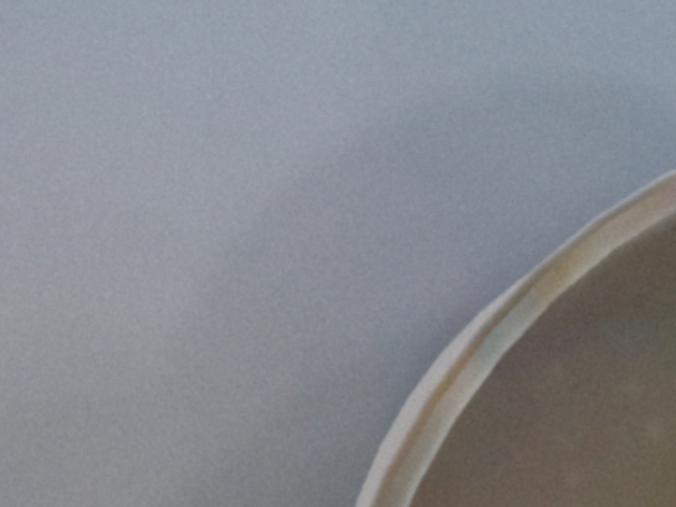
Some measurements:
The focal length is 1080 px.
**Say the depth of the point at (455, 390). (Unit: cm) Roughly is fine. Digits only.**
10

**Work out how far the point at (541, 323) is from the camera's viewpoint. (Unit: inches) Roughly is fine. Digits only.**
6

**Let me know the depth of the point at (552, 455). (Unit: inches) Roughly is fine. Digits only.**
6

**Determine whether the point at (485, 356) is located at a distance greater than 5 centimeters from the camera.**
yep

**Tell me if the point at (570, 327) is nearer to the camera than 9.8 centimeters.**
nope

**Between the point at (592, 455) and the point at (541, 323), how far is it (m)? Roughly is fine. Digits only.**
0.02

